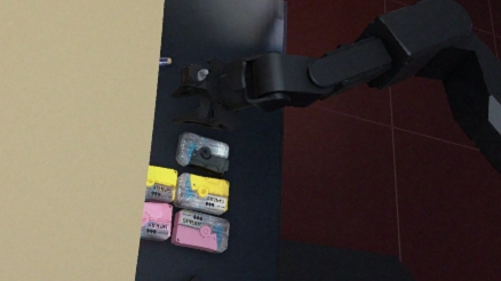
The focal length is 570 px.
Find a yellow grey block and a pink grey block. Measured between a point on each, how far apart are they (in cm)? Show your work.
Yellow grey block: pixel (198, 194), depth ≈ 95.3 cm
Pink grey block: pixel (203, 235), depth ≈ 92.8 cm
Difference in the image plane ≈ 6.3 cm
Depth difference = 95.3 - 92.8 = 2.5 cm
Straight-line distance = sqrt(difference in the image plane^2 + depth difference^2) = sqrt(6.3^2 + 2.5^2) = 6.8 cm
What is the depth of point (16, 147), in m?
0.41
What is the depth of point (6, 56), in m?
0.44
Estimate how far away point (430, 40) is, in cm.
85.8
